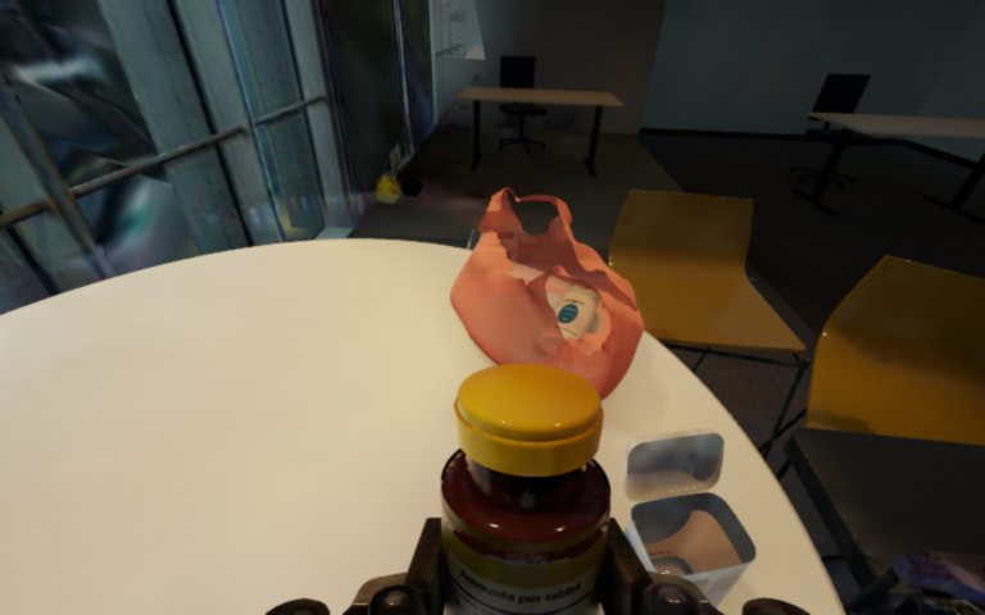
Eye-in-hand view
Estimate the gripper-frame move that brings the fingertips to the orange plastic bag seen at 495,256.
Left: 0.2 in, then up: 5.6 in, then forward: 11.7 in.
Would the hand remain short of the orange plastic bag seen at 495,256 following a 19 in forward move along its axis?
No.
